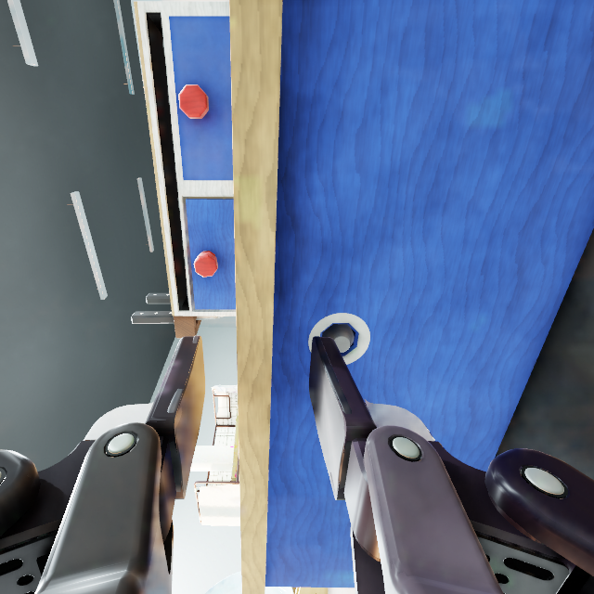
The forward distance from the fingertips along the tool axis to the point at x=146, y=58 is 0.327 m.
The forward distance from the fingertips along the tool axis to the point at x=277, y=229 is 0.020 m.
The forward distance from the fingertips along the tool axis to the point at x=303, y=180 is 0.020 m.
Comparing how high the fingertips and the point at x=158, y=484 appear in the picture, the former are higher.
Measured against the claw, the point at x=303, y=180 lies right.
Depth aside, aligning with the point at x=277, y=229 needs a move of 0.007 m right and 0.039 m up.
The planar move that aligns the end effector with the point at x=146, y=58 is 0.121 m left and 0.179 m up.
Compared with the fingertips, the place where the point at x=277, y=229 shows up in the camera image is higher.
